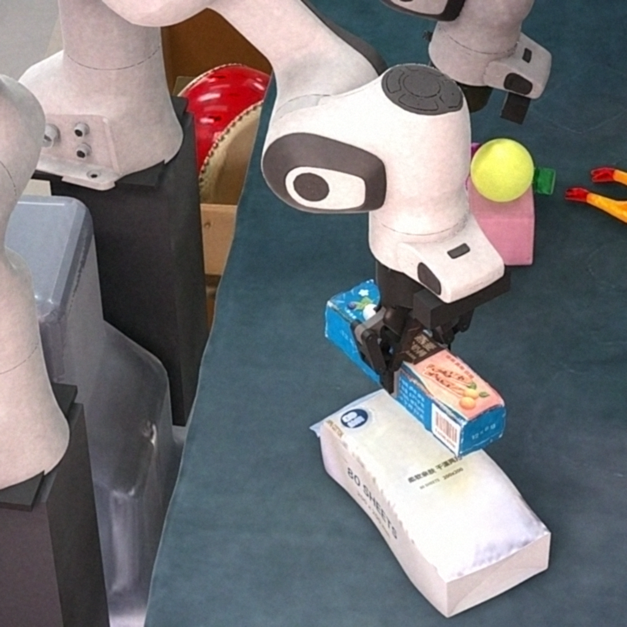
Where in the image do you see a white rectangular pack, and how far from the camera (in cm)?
[476, 550], 206.4 cm

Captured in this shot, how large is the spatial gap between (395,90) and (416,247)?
149 mm

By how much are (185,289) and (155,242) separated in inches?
4.85

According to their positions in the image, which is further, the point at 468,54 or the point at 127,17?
the point at 468,54

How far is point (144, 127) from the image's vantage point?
8.352 feet

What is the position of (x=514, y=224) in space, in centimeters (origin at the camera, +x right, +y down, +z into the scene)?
(21.6, -9.6, 240.8)

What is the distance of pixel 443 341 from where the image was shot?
2.11 metres

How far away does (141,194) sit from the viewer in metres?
2.58

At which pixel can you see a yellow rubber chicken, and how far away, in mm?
(604, 202), 2490 mm

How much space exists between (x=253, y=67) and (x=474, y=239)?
1.58 meters

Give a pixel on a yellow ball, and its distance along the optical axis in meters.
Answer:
[505,162], 2.372 meters

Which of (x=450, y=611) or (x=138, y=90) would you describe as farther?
(x=138, y=90)

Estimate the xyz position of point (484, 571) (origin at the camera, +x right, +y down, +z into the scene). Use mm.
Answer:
(158, 238, 2072)

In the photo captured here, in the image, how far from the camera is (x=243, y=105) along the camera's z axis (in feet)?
10.02

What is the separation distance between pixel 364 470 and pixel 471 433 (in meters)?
0.13

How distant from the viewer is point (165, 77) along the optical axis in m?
2.56

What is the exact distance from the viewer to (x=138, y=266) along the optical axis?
2.65m

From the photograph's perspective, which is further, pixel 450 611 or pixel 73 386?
pixel 73 386

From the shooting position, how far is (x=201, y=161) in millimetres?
3053

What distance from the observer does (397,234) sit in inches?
77.13
